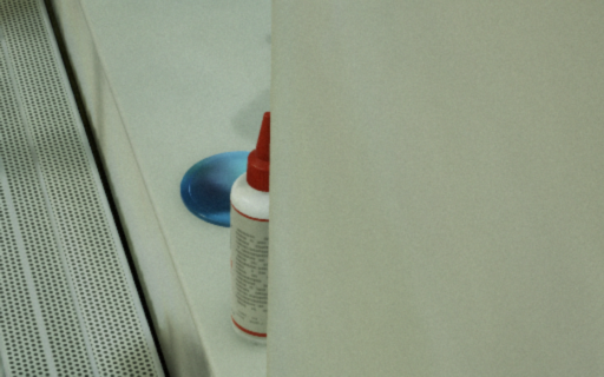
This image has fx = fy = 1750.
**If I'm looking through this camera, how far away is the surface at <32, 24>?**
161.9cm

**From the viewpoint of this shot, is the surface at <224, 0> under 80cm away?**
No

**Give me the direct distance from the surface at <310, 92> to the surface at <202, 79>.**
48.3cm

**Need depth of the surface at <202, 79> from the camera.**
124.5cm

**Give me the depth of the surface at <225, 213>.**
111.7cm

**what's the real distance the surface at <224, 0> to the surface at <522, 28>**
83.4cm

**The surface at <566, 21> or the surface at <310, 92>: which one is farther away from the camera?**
The surface at <310, 92>

